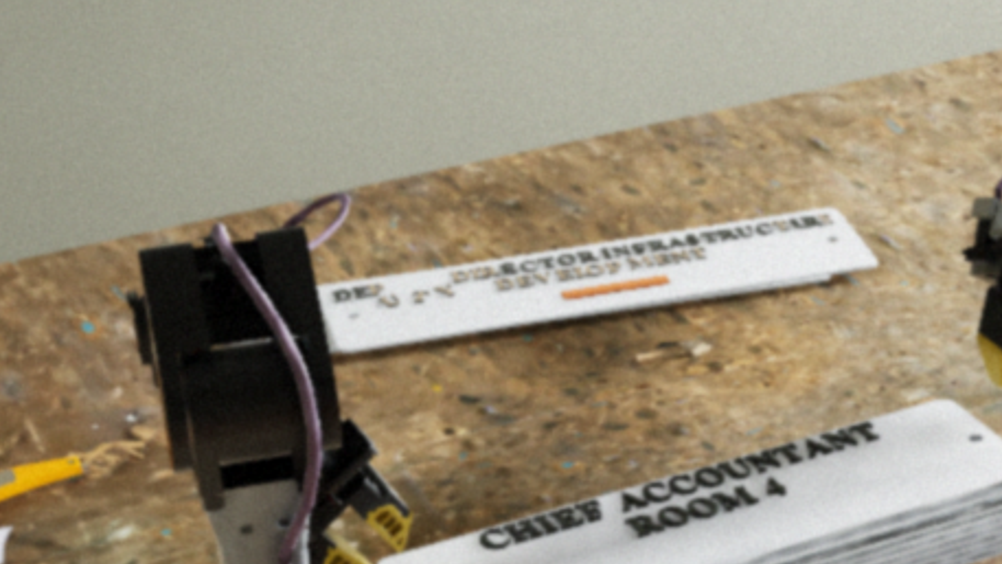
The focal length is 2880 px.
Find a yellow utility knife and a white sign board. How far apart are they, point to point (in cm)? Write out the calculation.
Yellow utility knife: at (66, 468), depth ≈ 223.5 cm
White sign board: at (739, 246), depth ≈ 252.9 cm
Difference in the image plane ≈ 56.3 cm
Depth difference = 252.9 − 223.5 = 29.4 cm
Distance = √(difference in the image plane² + depth difference²) = √(56.3² + 29.4²) = 63.5 cm
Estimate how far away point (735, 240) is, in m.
2.541
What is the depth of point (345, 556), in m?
1.888
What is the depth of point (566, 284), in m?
2.478
